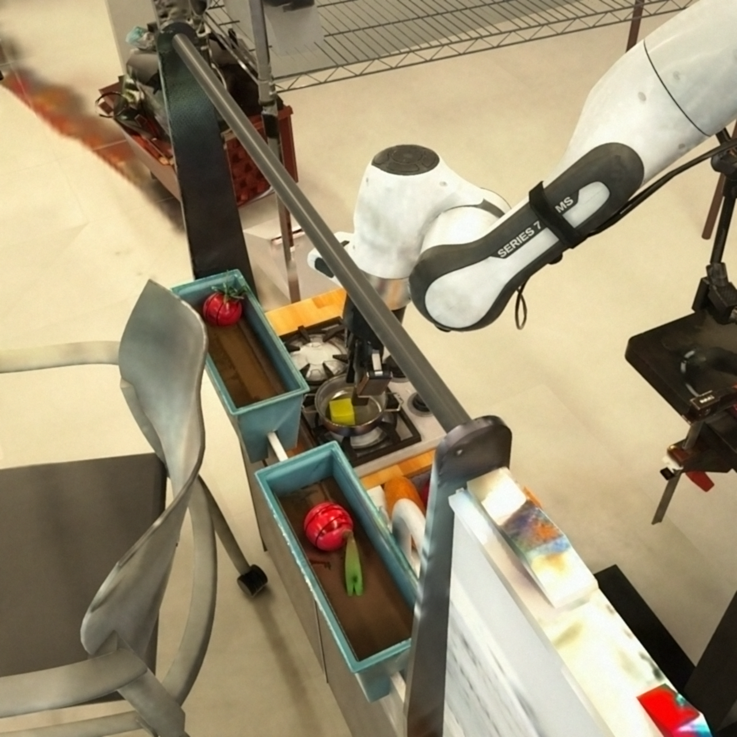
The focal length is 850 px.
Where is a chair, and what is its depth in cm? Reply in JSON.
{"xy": [77, 652], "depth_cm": 112.0}
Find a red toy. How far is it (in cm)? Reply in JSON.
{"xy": [219, 311], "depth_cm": 116.1}
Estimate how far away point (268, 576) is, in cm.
170.3
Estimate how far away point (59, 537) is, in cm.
124.6
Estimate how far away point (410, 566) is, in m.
0.86
